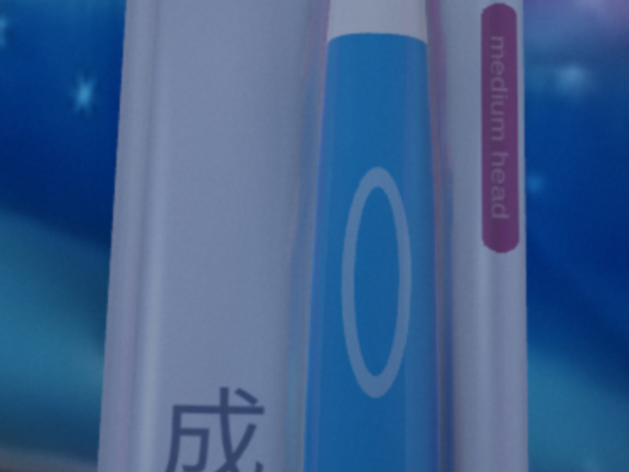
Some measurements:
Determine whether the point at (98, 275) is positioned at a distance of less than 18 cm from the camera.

No

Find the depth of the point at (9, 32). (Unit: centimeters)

46 cm

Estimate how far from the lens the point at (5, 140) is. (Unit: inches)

18 in

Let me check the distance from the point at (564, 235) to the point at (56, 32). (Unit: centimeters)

19 cm

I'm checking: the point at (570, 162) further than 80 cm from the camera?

No

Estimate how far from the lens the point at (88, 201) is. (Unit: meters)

0.45 m

